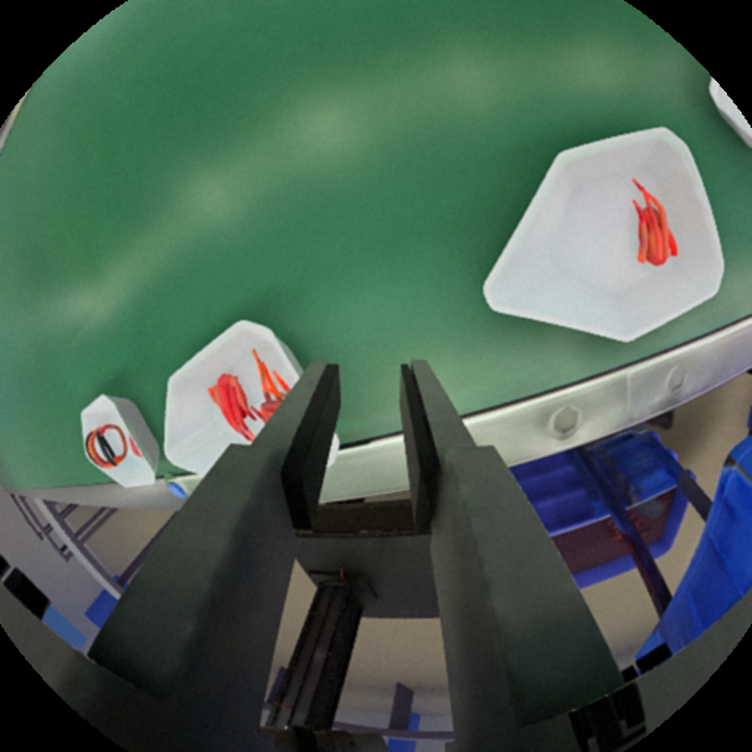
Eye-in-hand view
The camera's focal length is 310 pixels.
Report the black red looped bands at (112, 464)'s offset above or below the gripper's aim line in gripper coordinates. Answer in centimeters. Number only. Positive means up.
-11.5

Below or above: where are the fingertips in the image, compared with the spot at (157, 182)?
Below.

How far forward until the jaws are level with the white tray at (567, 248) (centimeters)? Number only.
5.3

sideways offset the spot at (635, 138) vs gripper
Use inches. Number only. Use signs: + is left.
-4.3

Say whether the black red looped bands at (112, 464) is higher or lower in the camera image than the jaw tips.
Lower.

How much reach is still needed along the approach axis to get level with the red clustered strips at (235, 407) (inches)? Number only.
2.7

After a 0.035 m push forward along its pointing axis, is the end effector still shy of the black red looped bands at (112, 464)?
Yep.

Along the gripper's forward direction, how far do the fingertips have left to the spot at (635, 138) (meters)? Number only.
0.026

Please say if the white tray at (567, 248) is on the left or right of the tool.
right

